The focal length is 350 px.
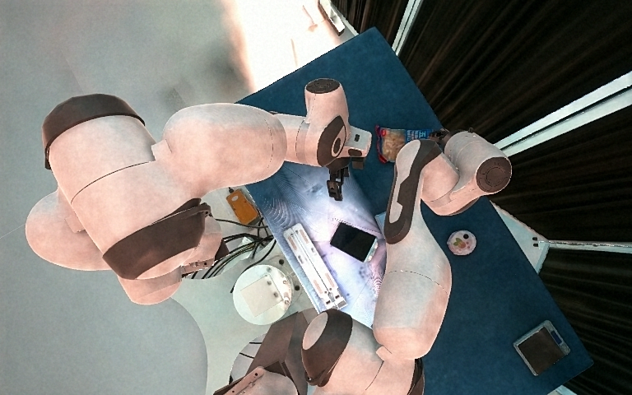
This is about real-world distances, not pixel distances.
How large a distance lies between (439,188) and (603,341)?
996mm

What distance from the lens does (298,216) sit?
1.029 metres

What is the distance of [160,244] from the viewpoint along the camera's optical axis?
351mm

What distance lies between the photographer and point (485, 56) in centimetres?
104.4

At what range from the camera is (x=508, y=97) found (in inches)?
41.04

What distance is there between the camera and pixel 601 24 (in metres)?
0.689

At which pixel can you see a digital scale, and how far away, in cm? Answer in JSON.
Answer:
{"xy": [551, 346], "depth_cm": 96.9}

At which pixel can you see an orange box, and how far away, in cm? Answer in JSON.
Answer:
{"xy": [248, 216], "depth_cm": 175.4}

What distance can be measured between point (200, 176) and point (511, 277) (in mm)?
969

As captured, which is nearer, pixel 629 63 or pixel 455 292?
pixel 629 63

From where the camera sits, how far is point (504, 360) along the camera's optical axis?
0.983m

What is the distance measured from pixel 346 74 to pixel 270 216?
0.498 m

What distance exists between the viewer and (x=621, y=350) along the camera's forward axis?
3.576 ft

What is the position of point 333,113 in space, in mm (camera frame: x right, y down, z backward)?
(35, -168, -687)

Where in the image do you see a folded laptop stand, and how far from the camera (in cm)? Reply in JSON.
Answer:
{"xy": [333, 295], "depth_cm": 99.0}

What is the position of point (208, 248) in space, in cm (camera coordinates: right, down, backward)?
(-29.3, 13.8, -94.2)

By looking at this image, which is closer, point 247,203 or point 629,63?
point 629,63

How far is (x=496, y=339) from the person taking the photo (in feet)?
3.243

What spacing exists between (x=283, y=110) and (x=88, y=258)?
29.59 inches

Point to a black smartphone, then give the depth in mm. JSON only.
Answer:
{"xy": [347, 238], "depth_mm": 954}

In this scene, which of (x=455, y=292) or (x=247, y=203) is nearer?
(x=455, y=292)
